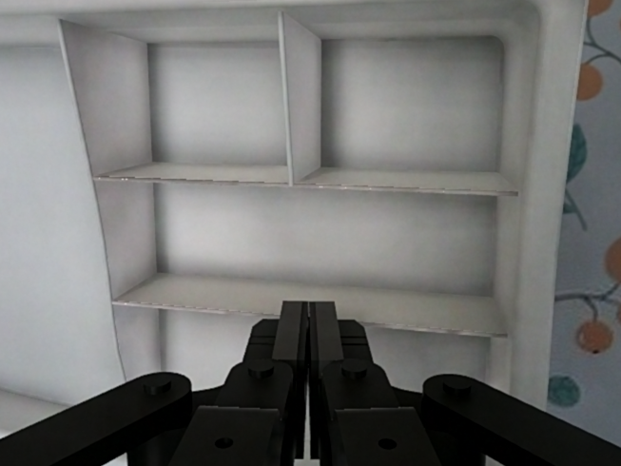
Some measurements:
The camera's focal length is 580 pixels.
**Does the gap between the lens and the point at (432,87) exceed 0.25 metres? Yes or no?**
no

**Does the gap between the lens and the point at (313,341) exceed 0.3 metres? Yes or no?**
no

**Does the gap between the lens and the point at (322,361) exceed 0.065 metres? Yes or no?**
yes

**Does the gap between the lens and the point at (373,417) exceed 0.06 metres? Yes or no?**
yes

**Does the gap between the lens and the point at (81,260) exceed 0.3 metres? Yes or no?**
no

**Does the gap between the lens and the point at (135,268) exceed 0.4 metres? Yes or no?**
no

